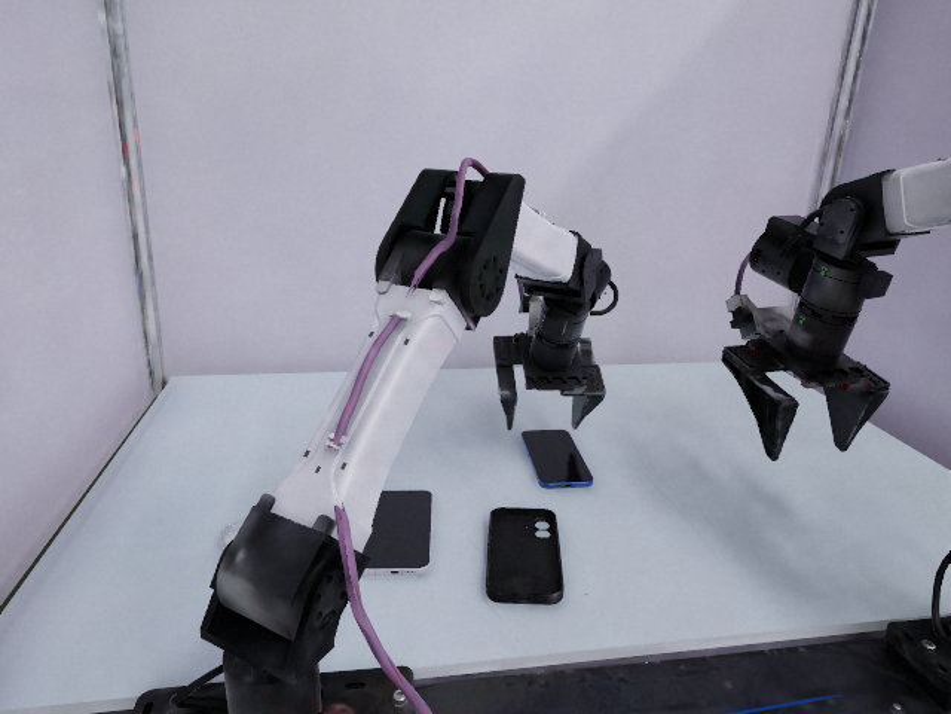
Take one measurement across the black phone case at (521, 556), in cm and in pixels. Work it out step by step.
Physical size ≈ 7.8 cm
Endpoints: (487, 556), (561, 556)
Size in the image = 561 - 487 = 74 px
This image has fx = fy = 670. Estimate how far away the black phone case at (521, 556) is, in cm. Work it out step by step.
Depth = focal length * physical size / size in the image = 670 * 7.8 / 74 = 70.6 cm
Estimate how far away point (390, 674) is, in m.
0.387
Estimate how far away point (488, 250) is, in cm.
52.9
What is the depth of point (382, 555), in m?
0.691
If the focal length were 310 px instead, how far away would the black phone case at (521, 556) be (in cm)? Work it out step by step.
Depth = focal length * physical size / size in the image = 310 * 7.8 / 74 = 32.7 cm
